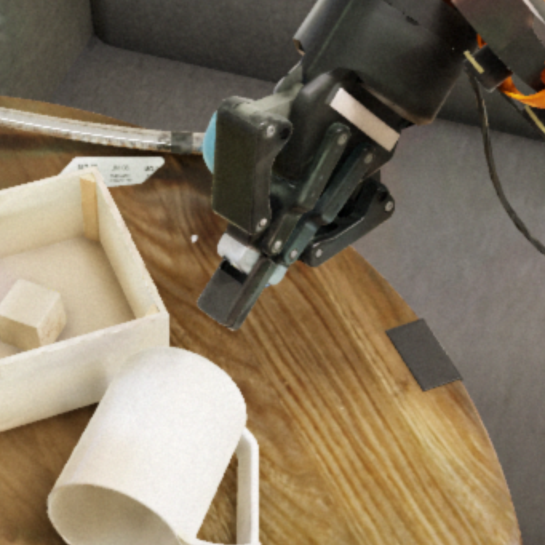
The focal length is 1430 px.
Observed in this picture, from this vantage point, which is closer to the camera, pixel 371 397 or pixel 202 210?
pixel 371 397

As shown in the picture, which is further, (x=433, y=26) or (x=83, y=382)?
(x=83, y=382)

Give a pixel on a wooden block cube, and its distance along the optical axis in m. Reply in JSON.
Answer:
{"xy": [34, 322], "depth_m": 0.844}

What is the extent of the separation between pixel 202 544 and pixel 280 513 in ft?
0.27

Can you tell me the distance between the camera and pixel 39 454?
0.82 m

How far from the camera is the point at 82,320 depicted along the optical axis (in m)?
0.89

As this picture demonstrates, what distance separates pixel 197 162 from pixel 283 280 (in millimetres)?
122

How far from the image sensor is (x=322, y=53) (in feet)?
2.08

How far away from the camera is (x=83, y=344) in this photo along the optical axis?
80.5cm

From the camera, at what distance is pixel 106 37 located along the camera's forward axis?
2.06 m

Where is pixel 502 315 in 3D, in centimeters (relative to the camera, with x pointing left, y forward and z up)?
(-28.1, 175.9, -5.3)

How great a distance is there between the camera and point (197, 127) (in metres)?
1.94

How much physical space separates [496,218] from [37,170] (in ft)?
3.24

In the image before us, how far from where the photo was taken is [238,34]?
6.429 ft

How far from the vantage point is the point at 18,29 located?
1.83 m

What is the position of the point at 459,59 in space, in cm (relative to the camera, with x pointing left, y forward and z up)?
(-8.4, 64.5, 9.5)

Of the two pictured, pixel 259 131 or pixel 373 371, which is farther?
pixel 373 371

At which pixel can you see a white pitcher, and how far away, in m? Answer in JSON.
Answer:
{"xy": [139, 427], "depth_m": 0.743}

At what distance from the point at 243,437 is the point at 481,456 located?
14.2 cm
